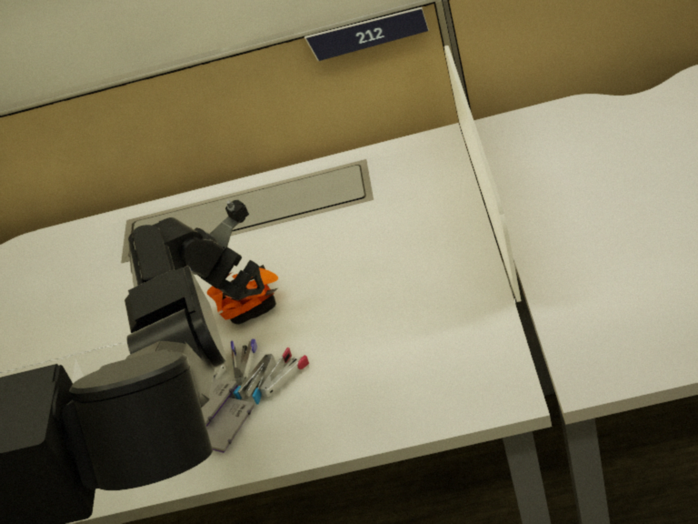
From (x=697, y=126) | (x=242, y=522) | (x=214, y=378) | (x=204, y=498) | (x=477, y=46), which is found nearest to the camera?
(x=204, y=498)

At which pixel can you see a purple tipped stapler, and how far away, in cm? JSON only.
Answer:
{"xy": [242, 372], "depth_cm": 172.8}

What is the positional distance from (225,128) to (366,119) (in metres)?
0.28

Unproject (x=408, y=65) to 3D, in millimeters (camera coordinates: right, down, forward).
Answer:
(117, -384, 2106)

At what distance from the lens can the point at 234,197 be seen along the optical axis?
7.041 ft

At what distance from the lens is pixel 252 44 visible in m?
2.05

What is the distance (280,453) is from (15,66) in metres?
1.07

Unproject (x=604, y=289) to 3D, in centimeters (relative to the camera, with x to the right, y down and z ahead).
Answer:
(40.4, 4.4, 169.9)

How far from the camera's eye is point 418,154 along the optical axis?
2109 millimetres

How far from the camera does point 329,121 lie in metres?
2.17

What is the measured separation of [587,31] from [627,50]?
0.10 meters

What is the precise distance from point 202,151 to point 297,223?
29.7cm

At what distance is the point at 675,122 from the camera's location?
198.6 centimetres

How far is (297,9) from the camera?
7.083ft

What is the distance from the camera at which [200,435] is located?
1.07 metres

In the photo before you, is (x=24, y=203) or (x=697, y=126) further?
(x=24, y=203)

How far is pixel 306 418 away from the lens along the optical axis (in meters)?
1.65

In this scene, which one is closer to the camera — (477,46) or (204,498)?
(204,498)
